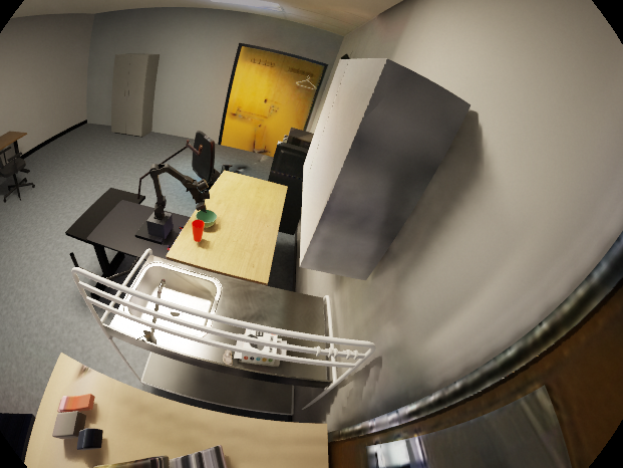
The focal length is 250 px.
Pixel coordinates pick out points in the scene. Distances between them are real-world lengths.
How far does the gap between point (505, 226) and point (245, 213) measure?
1.721m

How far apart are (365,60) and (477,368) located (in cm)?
94.8

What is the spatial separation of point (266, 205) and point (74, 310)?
6.814 feet

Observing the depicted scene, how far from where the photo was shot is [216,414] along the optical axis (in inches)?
32.90

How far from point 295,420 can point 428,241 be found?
153.4 cm

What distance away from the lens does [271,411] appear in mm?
1453

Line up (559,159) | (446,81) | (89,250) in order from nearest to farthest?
1. (559,159)
2. (446,81)
3. (89,250)

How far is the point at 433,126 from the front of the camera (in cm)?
62.6

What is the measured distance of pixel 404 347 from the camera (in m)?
0.691

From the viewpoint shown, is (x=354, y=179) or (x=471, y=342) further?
(x=354, y=179)

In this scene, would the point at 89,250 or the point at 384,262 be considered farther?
the point at 89,250

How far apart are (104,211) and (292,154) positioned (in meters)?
1.964

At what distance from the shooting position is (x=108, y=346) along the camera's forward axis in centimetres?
144.7

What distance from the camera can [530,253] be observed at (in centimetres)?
37.1

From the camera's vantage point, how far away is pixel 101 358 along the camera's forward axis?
53.12 inches

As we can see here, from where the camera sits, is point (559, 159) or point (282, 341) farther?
point (282, 341)

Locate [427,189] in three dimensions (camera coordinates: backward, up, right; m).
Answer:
(-0.783, 0.150, 0.394)

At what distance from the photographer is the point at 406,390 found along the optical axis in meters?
0.608

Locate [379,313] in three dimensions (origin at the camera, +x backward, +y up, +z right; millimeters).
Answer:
(-896, -300, 257)

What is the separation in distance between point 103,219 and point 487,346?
7.588 ft

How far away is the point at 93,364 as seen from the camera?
127.6 cm

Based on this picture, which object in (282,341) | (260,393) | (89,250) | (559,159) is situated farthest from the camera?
(89,250)

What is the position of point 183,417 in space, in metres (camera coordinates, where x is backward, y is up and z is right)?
(-0.768, -0.772, -0.536)
